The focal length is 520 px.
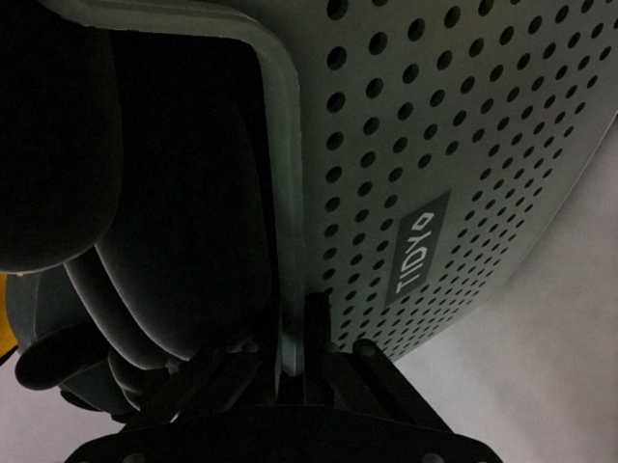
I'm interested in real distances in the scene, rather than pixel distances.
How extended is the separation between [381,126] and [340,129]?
0.013 meters

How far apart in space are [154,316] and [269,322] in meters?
0.033

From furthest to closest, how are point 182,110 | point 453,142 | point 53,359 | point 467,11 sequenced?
point 53,359
point 453,142
point 467,11
point 182,110

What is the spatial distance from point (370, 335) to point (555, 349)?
0.139m

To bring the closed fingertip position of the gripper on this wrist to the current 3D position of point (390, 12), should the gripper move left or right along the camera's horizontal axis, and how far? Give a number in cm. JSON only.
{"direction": "right", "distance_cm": 2.2}

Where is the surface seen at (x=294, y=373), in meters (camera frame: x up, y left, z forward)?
(-0.050, 0.005, 0.181)

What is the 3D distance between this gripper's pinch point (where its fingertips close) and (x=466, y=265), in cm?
9.7

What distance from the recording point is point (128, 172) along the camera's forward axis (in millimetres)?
94

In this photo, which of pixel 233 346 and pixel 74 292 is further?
pixel 74 292

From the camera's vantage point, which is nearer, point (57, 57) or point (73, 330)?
point (57, 57)

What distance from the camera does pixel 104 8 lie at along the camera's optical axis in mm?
68

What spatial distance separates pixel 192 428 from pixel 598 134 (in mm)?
189

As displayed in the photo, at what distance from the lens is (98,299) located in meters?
0.148

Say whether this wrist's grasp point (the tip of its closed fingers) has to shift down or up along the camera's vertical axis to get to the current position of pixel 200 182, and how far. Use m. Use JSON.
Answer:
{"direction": "up", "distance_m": 0.035}

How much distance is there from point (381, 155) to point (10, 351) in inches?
9.63

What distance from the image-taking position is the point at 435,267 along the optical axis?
0.678ft

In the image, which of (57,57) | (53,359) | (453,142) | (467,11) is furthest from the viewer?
(53,359)

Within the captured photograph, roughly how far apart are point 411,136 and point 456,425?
38.0 centimetres

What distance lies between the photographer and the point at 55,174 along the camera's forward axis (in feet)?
0.250

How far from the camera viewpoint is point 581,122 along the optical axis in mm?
189

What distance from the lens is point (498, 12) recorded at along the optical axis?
12.4cm

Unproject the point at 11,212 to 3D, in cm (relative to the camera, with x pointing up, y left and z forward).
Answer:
(0.3, 4.4, 7.6)

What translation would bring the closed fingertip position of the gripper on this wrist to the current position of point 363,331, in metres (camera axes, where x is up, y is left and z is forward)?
(-0.016, -0.028, 0.045)

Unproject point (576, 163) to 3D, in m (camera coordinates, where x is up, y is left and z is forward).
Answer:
(0.028, -0.112, 0.216)

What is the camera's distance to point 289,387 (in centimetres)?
17.7

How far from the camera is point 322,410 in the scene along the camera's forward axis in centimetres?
11.5

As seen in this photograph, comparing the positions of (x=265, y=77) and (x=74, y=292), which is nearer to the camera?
(x=265, y=77)
